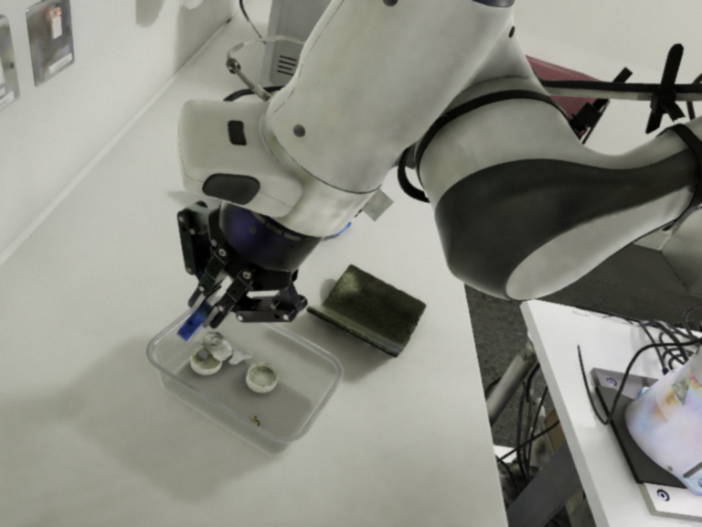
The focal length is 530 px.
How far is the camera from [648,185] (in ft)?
0.90

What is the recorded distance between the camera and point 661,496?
758mm

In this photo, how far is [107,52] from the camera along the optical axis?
75.2 centimetres

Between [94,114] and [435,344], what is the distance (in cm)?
57.5

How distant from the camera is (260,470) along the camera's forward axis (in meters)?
0.48

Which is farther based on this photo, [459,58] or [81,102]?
[81,102]

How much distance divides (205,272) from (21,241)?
0.33m

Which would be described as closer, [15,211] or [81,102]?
[15,211]

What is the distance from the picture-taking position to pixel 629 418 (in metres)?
0.84

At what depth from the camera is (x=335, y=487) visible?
489 millimetres

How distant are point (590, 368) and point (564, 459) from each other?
0.539ft

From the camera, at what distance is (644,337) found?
105.1cm

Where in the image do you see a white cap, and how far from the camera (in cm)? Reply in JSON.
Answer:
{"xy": [266, 381], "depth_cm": 55.7}

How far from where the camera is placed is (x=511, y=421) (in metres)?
1.80

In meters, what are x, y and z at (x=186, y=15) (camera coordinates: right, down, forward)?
(-0.335, -0.504, 1.076)

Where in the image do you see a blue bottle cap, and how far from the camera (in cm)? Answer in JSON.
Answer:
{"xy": [188, 329], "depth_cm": 46.0}

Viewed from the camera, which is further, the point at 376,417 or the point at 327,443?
the point at 376,417

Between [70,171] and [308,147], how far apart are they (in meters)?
0.55

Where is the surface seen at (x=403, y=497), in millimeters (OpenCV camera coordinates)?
(49, 220, 498)
